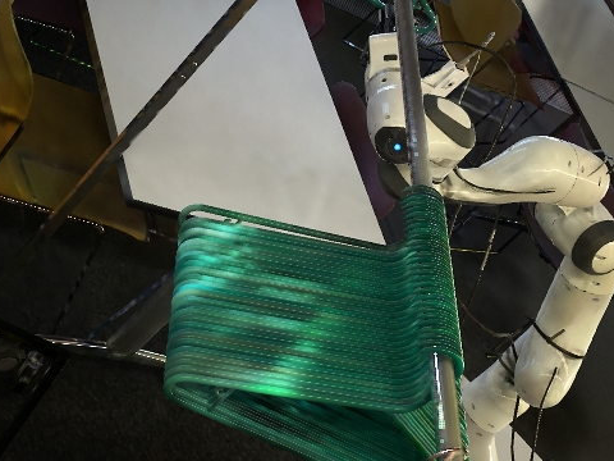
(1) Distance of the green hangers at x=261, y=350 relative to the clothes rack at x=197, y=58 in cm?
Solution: 120 cm
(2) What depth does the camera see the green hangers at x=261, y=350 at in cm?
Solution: 138 cm
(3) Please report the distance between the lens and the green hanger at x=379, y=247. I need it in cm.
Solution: 155 cm
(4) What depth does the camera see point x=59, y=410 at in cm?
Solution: 314 cm
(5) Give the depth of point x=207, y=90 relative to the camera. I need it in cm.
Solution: 301 cm
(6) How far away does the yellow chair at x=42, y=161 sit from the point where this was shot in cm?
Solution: 300 cm
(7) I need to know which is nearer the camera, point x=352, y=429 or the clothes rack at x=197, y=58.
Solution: Point x=352, y=429
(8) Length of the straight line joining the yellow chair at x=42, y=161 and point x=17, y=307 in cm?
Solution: 45 cm
